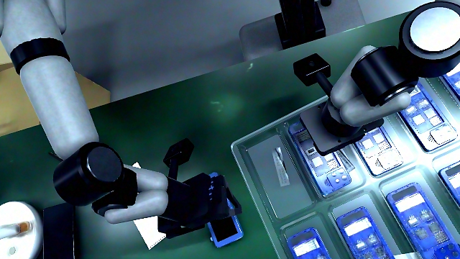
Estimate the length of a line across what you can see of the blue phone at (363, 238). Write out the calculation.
Real span ~ 5.5 cm
Opposite edges: (349, 247), (379, 230)
Span in pixels = sqrt((379 - 349)**2 + (247 - 230)**2) = 34 px
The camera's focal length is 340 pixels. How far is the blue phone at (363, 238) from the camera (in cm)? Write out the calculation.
Distance from the camera = focal length * real span / span in pixels = 340 * 5.5 / 34 = 55.0 cm
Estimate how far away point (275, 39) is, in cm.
132.7
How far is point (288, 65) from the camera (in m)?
0.678
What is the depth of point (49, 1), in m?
0.451
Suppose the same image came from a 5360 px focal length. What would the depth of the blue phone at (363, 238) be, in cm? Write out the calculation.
Distance from the camera = focal length * real span / span in pixels = 5360 * 5.5 / 34 = 867.1 cm
